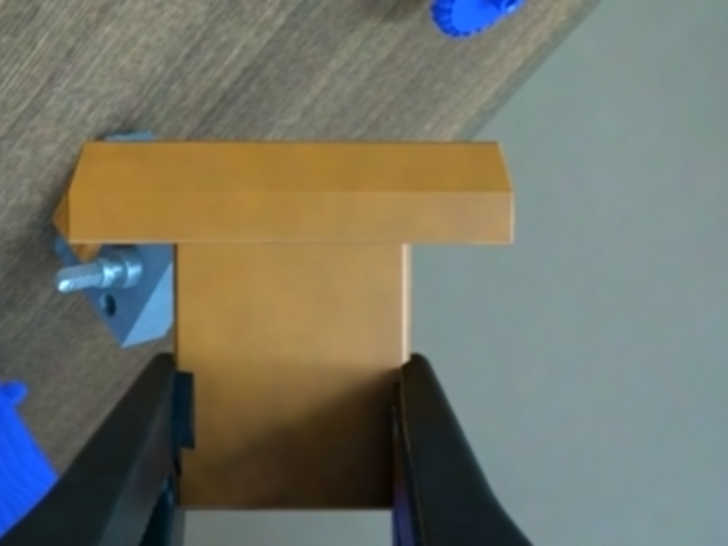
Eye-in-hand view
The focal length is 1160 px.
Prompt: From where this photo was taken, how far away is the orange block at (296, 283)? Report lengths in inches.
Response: 5.3in

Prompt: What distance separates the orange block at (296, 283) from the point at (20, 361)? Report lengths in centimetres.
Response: 51.3cm

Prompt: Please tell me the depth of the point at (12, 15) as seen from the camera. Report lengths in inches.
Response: 16.3in

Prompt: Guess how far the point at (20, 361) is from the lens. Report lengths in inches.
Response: 24.2in

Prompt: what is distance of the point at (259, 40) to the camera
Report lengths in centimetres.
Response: 52.3cm

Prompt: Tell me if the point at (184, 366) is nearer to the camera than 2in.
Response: no

